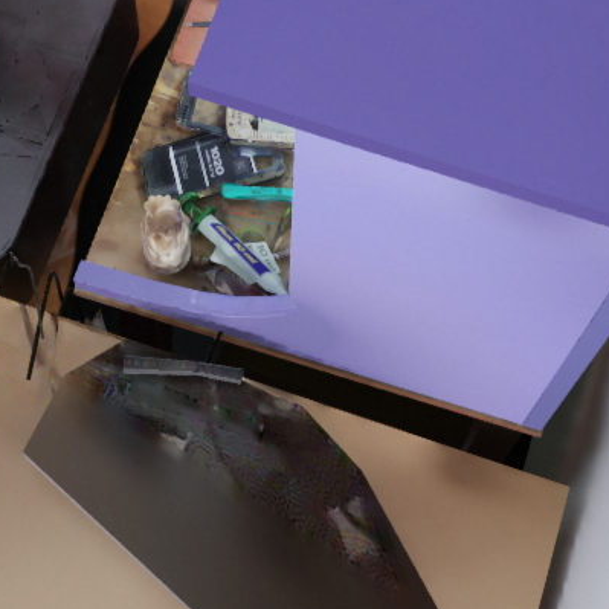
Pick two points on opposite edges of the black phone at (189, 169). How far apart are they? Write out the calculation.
Actual size: about 12.3 cm
Endpoints: (145, 181), (271, 148)
Apparent size = sqrt((271 - 145)^2 + (181 - 148)^2) = 130 px
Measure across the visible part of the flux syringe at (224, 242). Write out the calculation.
Actual size: about 12.2 cm
Endpoints: (181, 196), (271, 292)
Apparent size = sqrt((271 - 181)^2 + (292 - 196)^2) = 132 px
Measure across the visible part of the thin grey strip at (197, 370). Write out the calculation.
Actual size: about 10.3 cm
Endpoints: (123, 363), (242, 375)
Apparent size = sqrt((242 - 123)^2 + (375 - 363)^2) = 120 px
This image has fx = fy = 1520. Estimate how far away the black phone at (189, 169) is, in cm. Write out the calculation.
Depth = focal length * actual size / apparent size = 1520 * 12.3 / 130 = 143.8 cm
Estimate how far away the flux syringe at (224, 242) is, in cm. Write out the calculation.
Depth = focal length * actual size / apparent size = 1520 * 12.2 / 132 = 140.5 cm
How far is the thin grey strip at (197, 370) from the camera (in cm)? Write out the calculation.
Depth = focal length * actual size / apparent size = 1520 * 10.3 / 120 = 130.5 cm
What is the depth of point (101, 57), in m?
2.01
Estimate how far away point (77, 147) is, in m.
2.03
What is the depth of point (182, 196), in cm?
143.3
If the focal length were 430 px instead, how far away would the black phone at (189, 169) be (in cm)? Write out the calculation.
Depth = focal length * actual size / apparent size = 430 * 12.3 / 130 = 40.7 cm
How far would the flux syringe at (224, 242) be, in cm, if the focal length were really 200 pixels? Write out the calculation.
Depth = focal length * actual size / apparent size = 200 * 12.2 / 132 = 18.5 cm
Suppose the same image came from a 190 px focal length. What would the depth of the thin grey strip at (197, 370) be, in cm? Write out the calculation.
Depth = focal length * actual size / apparent size = 190 * 10.3 / 120 = 16.3 cm
